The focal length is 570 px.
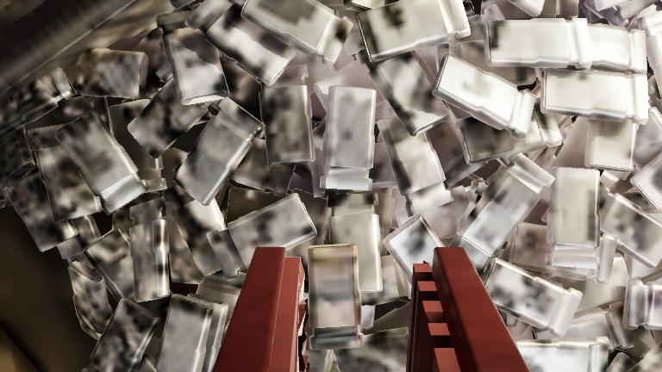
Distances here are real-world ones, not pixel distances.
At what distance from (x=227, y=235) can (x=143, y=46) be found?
3.8 centimetres

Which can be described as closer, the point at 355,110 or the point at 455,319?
the point at 455,319

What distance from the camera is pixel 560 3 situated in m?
0.104

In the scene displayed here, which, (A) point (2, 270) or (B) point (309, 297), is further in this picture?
(A) point (2, 270)

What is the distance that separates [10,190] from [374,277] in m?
0.068

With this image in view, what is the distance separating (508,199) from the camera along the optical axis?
0.095m

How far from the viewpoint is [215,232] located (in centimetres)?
9.7

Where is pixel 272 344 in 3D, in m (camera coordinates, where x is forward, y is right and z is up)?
(0.057, -0.006, -0.016)

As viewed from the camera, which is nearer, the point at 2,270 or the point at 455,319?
the point at 455,319

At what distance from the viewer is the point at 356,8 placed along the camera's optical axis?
0.316ft

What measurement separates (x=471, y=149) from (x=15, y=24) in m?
0.080

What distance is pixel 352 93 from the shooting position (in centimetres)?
9.4

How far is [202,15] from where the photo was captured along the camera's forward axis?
0.093 metres

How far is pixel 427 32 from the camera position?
92 mm

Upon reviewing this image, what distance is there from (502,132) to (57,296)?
9.3 cm

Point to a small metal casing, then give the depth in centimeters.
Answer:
(326, 306), 9.2 centimeters

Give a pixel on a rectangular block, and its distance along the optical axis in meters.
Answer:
[406, 15], 0.092 meters

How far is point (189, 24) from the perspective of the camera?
9.3 centimetres

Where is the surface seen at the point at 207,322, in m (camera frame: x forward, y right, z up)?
(0.098, -0.021, -0.023)
